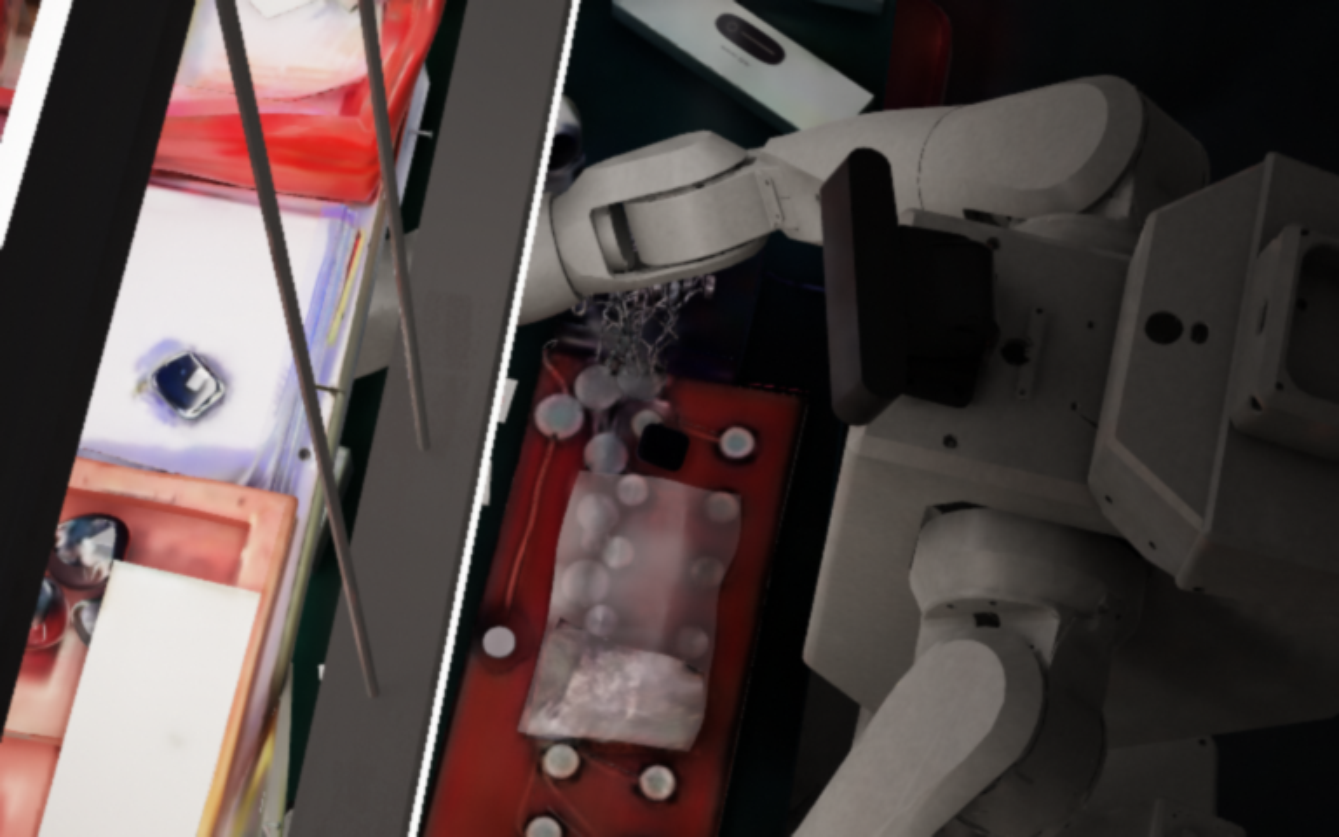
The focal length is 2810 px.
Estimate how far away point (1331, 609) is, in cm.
174.2
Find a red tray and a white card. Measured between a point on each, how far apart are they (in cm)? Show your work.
Red tray: at (210, 550), depth ≈ 195.4 cm
White card: at (133, 769), depth ≈ 186.8 cm
Offset across the image ≈ 14.7 cm
Depth offset = 195.4 - 186.8 = 8.6 cm
Distance = √(offset across the image² + depth offset²) = √(14.7² + 8.6²) = 17.0 cm
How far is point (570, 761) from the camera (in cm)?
252.0
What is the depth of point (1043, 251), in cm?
185.2
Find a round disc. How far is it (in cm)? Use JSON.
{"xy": [600, 391], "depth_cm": 267.2}
